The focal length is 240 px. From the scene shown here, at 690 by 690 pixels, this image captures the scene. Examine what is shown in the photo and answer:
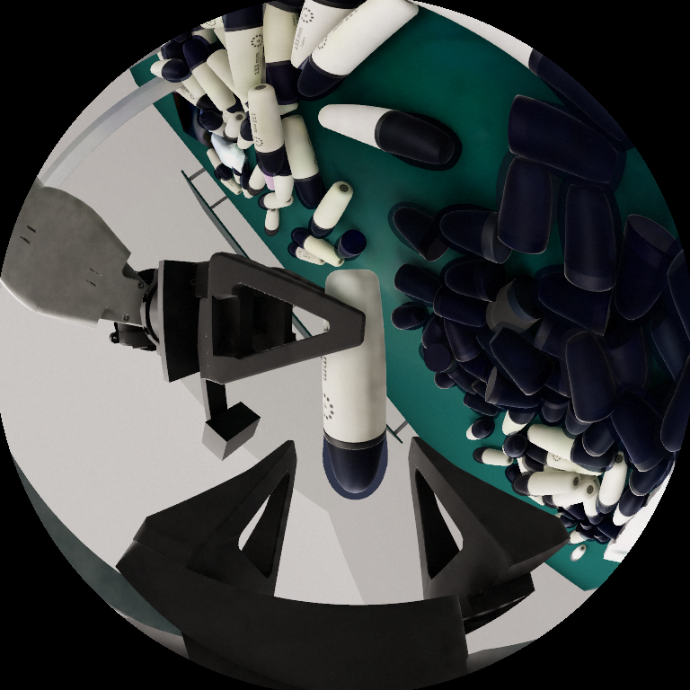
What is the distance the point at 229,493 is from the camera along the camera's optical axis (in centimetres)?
5.4

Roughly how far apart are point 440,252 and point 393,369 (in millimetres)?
530

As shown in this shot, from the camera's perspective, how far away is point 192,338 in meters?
0.121

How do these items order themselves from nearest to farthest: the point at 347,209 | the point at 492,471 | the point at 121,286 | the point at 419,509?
1. the point at 419,509
2. the point at 121,286
3. the point at 347,209
4. the point at 492,471

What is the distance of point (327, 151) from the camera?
0.225 m

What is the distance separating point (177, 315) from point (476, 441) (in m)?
0.639

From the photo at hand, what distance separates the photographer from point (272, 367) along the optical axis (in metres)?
0.111

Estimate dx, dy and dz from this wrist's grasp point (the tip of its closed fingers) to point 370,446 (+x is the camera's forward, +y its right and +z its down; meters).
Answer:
(0.017, 0.010, 0.006)

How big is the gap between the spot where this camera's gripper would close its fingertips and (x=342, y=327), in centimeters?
5.6

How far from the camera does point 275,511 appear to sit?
80 mm

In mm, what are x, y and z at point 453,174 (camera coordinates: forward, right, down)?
(142, 84, -131)

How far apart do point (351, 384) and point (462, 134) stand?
18.0 cm

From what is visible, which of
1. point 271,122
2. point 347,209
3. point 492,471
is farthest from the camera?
point 492,471

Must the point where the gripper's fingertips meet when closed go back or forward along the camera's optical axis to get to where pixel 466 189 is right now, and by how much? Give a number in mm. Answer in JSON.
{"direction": "forward", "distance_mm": 38}

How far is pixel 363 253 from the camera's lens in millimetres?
360

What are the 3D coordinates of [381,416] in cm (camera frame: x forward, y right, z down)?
(12.3, 1.9, 3.8)

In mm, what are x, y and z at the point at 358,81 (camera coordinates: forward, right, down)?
(116, 11, -221)

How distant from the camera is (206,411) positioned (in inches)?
6.21

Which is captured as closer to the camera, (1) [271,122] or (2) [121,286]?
(2) [121,286]

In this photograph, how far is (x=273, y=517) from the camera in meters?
0.078

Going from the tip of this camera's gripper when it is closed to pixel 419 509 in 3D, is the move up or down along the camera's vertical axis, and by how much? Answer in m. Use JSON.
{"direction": "down", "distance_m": 0.018}

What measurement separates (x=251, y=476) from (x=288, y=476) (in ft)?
0.101

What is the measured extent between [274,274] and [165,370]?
80 mm

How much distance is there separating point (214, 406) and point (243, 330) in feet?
0.281

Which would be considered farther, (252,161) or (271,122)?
(252,161)

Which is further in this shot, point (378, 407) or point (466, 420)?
point (466, 420)

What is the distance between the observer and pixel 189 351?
119 mm
